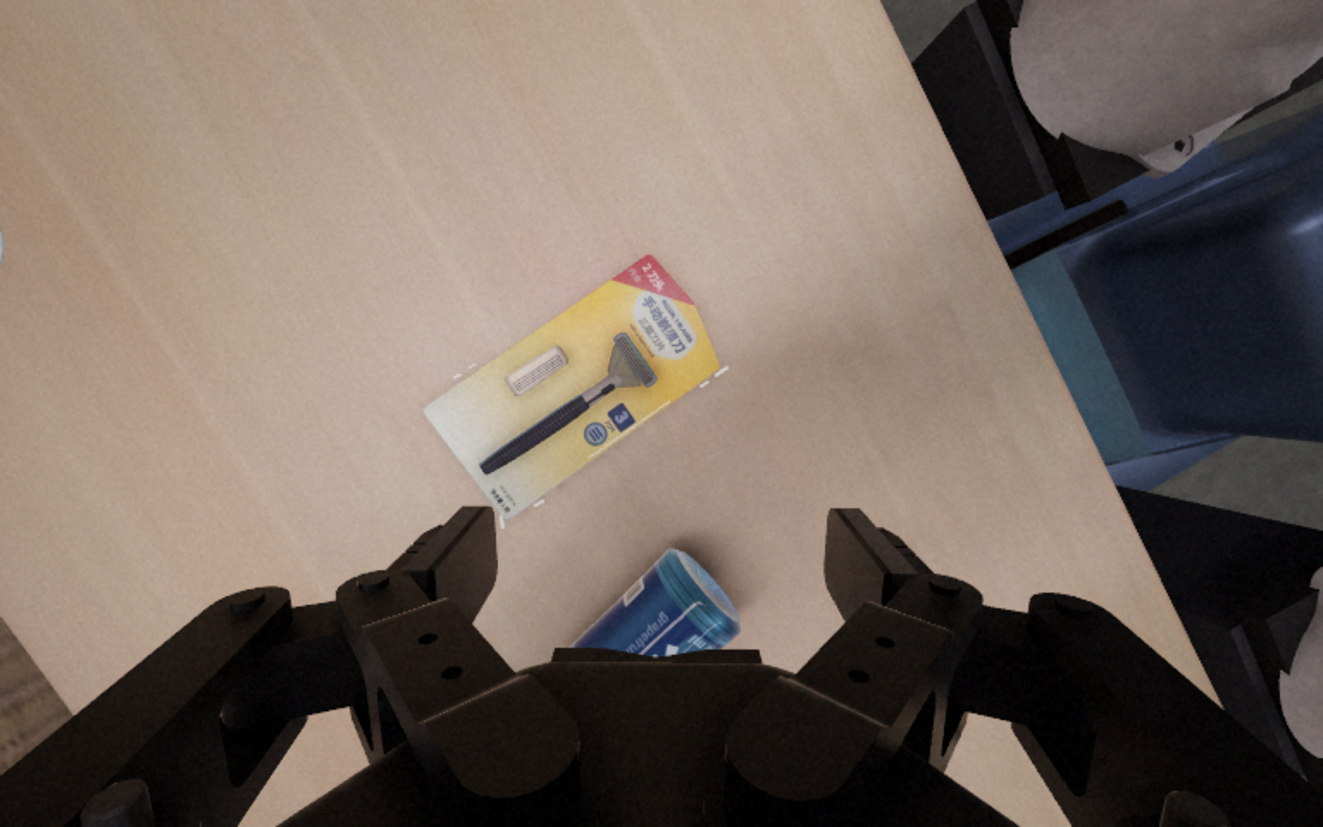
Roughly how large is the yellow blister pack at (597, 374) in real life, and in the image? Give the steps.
Physical size ≈ 18.8 cm
Opposite edges: (463, 467), (695, 308)
Size in the image = √((695 − 463)² + (467 − 308)²) = 281 px
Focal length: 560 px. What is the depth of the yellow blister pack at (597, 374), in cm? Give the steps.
Depth = focal length × physical size / size in the image = 560 × 18.8 / 281 = 37.5 cm
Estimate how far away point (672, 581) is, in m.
0.33
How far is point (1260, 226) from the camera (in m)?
0.40
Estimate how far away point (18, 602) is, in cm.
35.9
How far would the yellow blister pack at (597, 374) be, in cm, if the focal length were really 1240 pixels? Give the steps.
Depth = focal length × physical size / size in the image = 1240 × 18.8 / 281 = 83.0 cm
